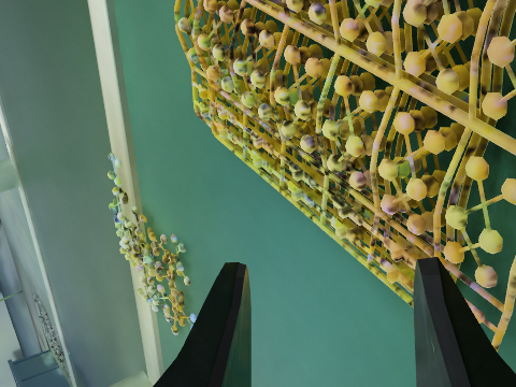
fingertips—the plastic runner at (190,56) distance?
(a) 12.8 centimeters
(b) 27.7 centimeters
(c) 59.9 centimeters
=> b
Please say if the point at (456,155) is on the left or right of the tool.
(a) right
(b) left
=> a
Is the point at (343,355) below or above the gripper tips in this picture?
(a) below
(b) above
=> a
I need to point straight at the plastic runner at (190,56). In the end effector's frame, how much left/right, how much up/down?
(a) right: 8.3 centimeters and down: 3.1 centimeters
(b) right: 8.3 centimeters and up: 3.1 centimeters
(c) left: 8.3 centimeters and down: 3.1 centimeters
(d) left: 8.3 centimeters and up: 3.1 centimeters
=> c
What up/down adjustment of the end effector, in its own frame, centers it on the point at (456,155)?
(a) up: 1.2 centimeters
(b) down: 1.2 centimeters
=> b
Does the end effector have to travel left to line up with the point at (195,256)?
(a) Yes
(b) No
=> a
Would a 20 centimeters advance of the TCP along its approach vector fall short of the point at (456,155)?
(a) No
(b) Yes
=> a
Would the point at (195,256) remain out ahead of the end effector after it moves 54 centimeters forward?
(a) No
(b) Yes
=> a
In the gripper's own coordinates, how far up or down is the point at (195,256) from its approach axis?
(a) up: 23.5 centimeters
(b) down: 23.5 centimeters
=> b
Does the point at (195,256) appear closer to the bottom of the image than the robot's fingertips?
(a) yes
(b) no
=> b
